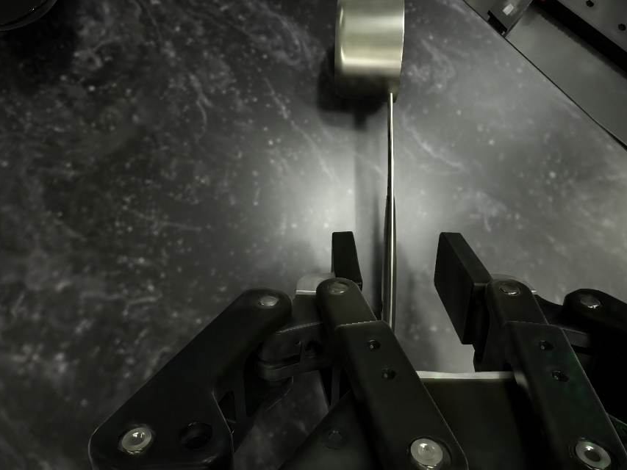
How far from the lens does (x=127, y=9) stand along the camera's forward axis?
21.3cm

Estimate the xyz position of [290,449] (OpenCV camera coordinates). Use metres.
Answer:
(-0.009, 0.081, 0.177)

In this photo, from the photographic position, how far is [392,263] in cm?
17.4

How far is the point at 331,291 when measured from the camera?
123 mm

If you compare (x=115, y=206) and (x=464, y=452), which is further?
(x=115, y=206)

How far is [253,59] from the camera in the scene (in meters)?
0.211

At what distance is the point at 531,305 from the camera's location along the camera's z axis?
118mm

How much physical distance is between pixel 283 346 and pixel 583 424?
0.219ft

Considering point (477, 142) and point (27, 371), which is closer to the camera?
point (27, 371)

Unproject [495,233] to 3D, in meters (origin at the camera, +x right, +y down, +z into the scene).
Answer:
(0.077, 0.000, 0.198)

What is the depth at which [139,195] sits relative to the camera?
0.641 ft

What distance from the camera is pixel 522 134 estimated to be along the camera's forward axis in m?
0.208

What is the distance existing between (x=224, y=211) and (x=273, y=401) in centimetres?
9.5

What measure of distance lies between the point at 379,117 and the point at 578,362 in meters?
0.140

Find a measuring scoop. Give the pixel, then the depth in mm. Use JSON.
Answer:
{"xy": [374, 76], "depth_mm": 178}

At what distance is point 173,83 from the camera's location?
207mm

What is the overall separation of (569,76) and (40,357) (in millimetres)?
343

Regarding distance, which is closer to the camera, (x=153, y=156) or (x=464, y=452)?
(x=464, y=452)
